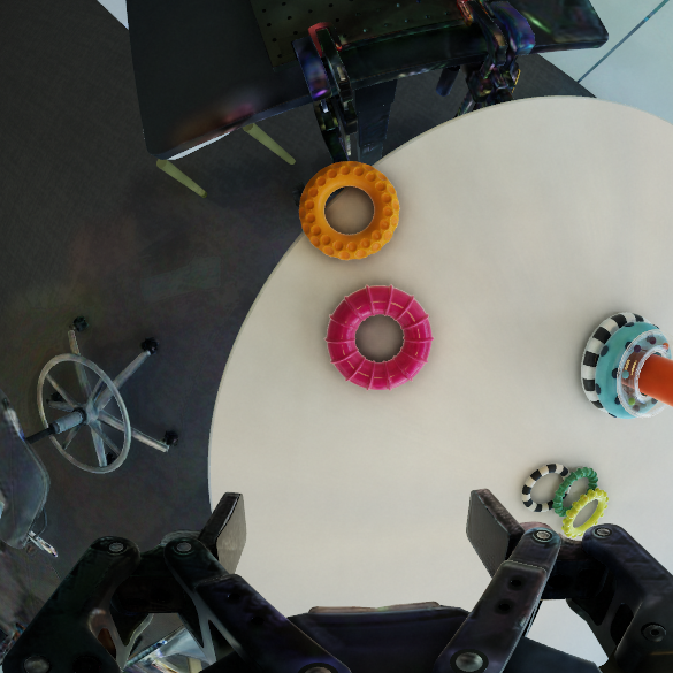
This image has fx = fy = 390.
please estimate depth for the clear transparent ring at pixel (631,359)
From the viewpoint of this photo, the clear transparent ring at pixel (631,359) is 27.7 centimetres away.
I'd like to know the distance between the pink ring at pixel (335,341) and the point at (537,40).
The pink ring at pixel (335,341) and the point at (537,40) are 43.6 centimetres apart.
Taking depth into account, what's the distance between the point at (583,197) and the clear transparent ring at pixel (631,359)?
The estimated distance from the clear transparent ring at pixel (631,359) to the point at (583,197) is 16.6 centimetres.
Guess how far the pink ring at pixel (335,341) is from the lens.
The camera depth at the pink ring at pixel (335,341) is 33.5 centimetres.
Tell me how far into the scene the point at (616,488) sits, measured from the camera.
The distance from the camera to the point at (616,488) is 36.9 centimetres.
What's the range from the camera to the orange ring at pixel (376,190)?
From the lens, the orange ring at pixel (376,190) is about 31.7 centimetres away.
